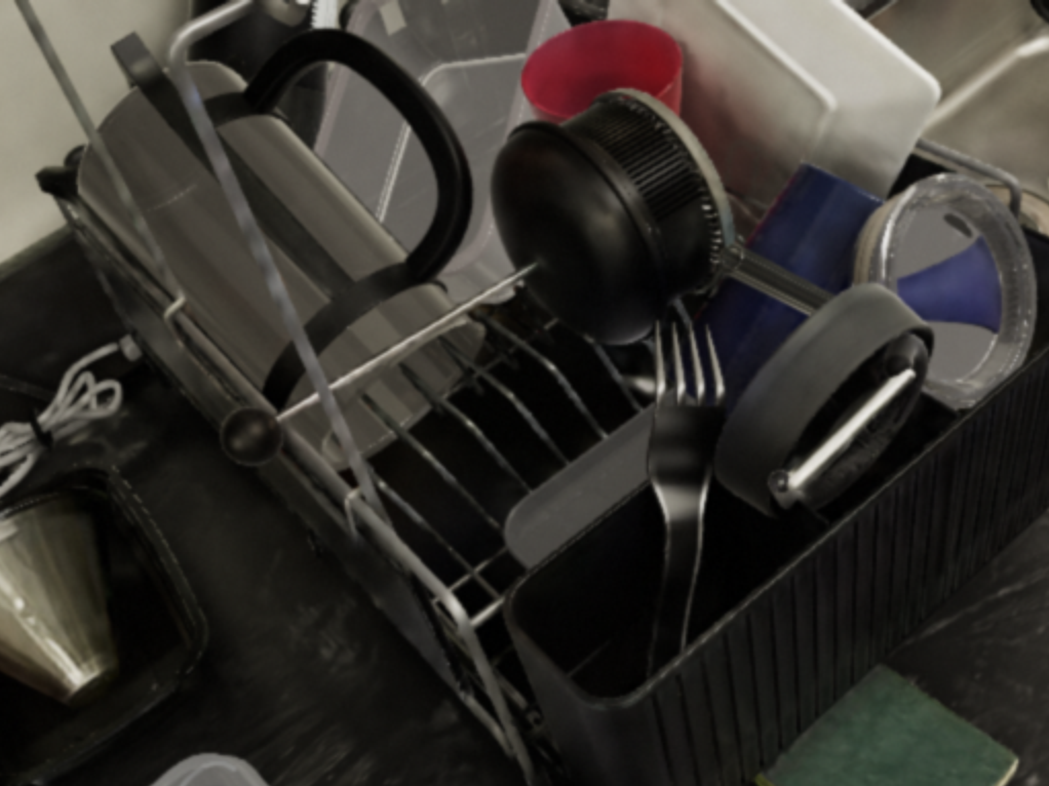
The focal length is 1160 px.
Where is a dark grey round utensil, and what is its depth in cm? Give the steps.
Position in the image: (826, 380)
Opposite edges: (747, 502), (905, 305)
Size in pixels = √((905 - 747)² + (502 - 305)²) = 253 px
True size ≈ 8.1 cm
Depth = focal length · true size / size in pixels = 1160 · 8.1 / 253 = 37.1 cm
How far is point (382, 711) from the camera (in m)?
0.551
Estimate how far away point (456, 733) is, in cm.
53.5
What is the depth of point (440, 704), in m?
0.547
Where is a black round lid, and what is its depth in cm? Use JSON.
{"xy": [600, 239], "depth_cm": 44.7}
